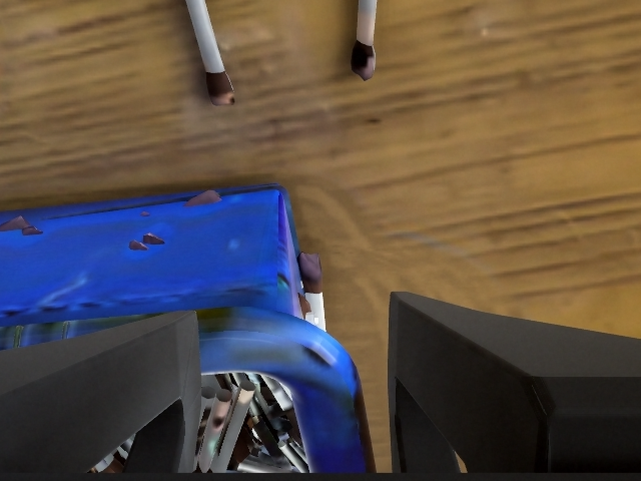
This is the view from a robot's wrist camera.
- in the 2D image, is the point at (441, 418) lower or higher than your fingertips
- Lower.
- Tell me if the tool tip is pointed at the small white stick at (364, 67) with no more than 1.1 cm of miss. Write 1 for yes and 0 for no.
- 0
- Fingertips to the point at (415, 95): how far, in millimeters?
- 91 mm.
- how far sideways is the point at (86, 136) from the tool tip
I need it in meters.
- 0.051 m to the left.
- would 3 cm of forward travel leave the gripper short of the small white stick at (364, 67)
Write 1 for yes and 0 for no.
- 1
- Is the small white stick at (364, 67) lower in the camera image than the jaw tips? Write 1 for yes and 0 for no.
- 0.
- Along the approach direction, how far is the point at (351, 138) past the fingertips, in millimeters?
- 90 mm.
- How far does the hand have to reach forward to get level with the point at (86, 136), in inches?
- 3.6 in.
